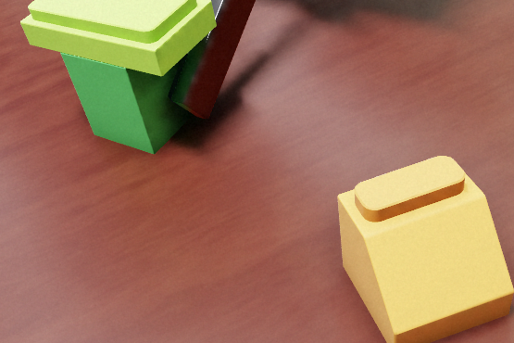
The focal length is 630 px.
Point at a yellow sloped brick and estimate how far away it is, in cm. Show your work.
Position in the image: (431, 217)
Opposite edges: (392, 171), (451, 334)
Size in pixels = √((451 - 392)² + (334 - 171)²) = 173 px
Actual size ≈ 4.3 cm
Distance = focal length · actual size / size in pixels = 630 · 4.3 / 173 = 15.7 cm
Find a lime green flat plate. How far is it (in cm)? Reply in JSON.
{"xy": [110, 27], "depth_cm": 20.2}
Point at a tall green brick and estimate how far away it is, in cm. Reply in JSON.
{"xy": [149, 118], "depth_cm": 22.5}
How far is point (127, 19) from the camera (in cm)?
20.1
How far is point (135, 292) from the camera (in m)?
0.189
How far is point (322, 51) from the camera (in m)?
0.261
